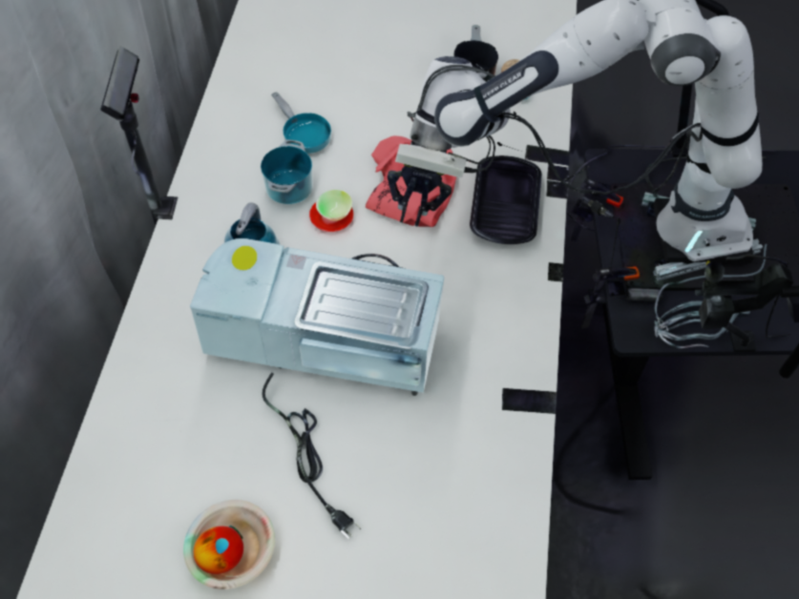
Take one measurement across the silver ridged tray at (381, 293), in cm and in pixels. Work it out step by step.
True size ≈ 23.2 cm
Endpoints: (302, 293), (421, 316)
Size in the image = √((421 − 302)² + (316 − 293)²) = 121 px
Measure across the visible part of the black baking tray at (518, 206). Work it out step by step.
True size ≈ 15.4 cm
Endpoints: (473, 197), (539, 202)
Size in the image = √((539 − 473)² + (202 − 197)²) = 66 px
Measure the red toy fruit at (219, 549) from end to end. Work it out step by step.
True size ≈ 8.4 cm
Endpoints: (194, 549), (243, 549)
Size in the image = 243 − 194 = 49 px
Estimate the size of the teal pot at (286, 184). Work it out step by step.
True size ≈ 14.8 cm
Endpoints: (284, 140), (288, 203)
Size in the image = √((288 − 284)² + (203 − 140)²) = 63 px
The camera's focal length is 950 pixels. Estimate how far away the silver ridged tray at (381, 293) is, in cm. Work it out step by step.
Distance = focal length × true size / size in the image = 950 × 23.2 / 121 = 182.1 cm
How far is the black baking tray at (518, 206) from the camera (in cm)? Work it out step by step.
Distance = focal length × true size / size in the image = 950 × 15.4 / 66 = 221.7 cm
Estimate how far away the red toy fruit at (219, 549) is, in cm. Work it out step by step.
Distance = focal length × true size / size in the image = 950 × 8.4 / 49 = 162.9 cm
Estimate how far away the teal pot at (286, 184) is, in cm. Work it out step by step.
Distance = focal length × true size / size in the image = 950 × 14.8 / 63 = 223.2 cm
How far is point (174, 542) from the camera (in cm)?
172.4
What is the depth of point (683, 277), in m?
2.187
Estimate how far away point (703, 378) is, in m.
2.925
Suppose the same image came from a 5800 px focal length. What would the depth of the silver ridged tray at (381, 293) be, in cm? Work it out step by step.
Distance = focal length × true size / size in the image = 5800 × 23.2 / 121 = 1112.1 cm
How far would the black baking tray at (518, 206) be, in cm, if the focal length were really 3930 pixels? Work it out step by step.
Distance = focal length × true size / size in the image = 3930 × 15.4 / 66 = 917.0 cm
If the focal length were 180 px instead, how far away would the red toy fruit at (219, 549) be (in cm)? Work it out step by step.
Distance = focal length × true size / size in the image = 180 × 8.4 / 49 = 30.9 cm
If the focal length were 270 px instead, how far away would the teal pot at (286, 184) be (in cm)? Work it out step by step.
Distance = focal length × true size / size in the image = 270 × 14.8 / 63 = 63.4 cm
